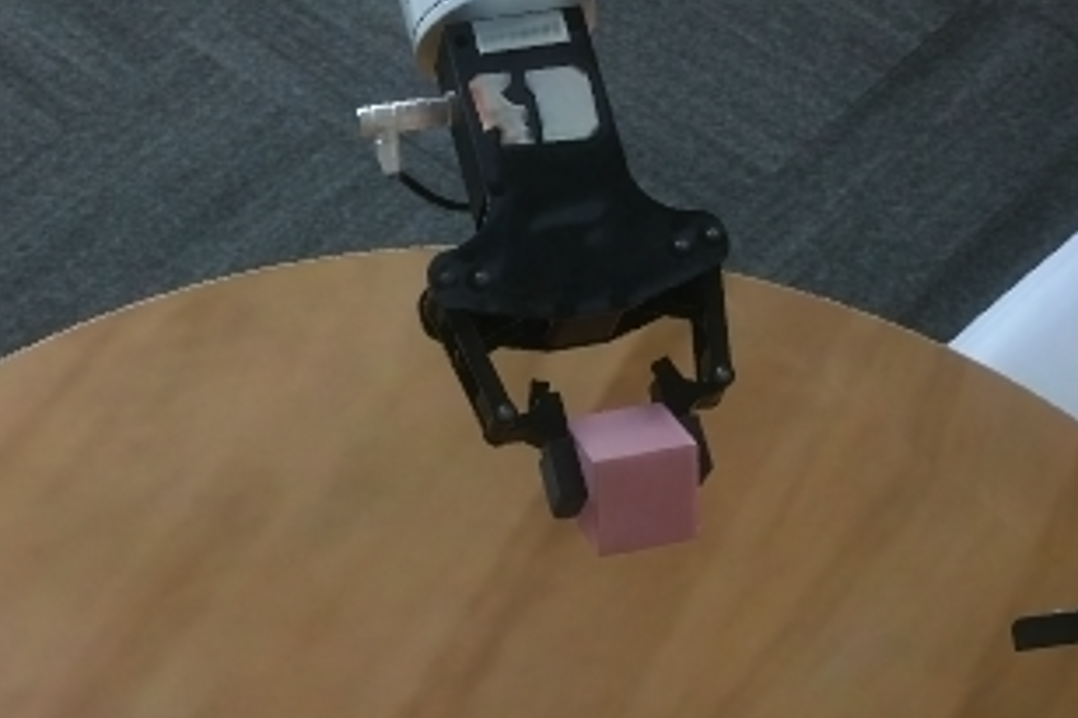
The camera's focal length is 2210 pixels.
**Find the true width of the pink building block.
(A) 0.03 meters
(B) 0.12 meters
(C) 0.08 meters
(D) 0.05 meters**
(A) 0.03 meters

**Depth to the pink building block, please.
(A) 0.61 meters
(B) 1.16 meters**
(A) 0.61 meters

